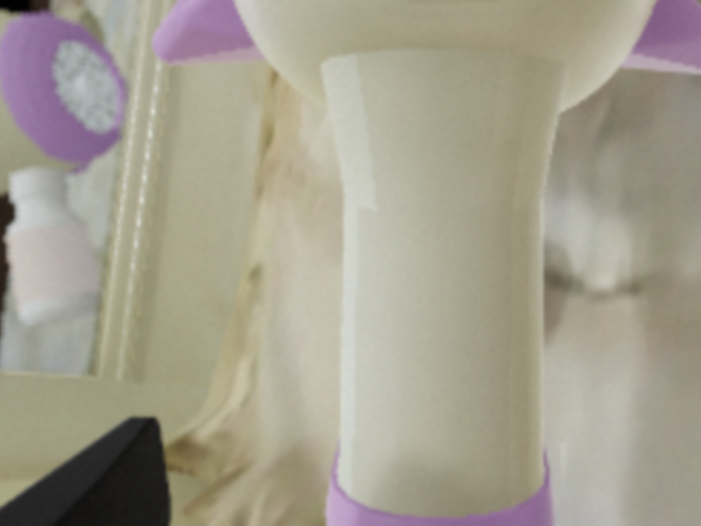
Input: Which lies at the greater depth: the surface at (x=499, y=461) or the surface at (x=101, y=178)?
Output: surface at (x=101, y=178)
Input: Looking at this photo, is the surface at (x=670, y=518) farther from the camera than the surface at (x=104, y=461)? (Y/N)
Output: Y
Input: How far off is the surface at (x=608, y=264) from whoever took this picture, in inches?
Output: 9.2
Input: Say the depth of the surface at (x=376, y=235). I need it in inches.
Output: 5.7
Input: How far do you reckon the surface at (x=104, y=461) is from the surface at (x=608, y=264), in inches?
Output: 6.0
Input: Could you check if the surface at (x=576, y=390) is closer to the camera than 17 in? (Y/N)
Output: Y
